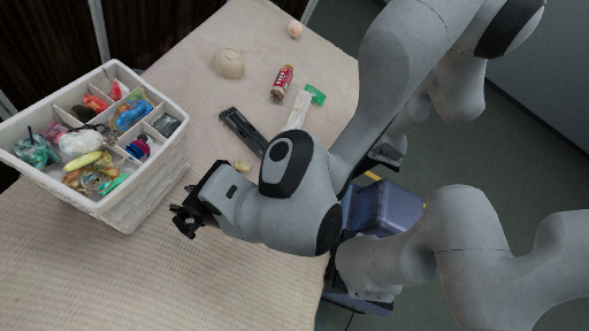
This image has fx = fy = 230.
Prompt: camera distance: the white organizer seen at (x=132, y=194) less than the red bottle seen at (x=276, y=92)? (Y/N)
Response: Y

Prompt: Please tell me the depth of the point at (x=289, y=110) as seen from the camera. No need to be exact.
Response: 84 cm

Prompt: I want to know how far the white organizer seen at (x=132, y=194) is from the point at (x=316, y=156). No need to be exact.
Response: 33 cm

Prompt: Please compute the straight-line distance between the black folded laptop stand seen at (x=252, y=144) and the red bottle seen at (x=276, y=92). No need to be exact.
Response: 22 cm

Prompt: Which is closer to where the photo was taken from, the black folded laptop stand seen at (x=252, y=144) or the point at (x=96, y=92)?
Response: the point at (x=96, y=92)

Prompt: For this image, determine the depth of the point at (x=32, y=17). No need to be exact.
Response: 74 cm

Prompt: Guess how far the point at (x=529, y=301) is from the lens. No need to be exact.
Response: 32 cm

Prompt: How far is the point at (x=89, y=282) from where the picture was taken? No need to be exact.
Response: 45 cm

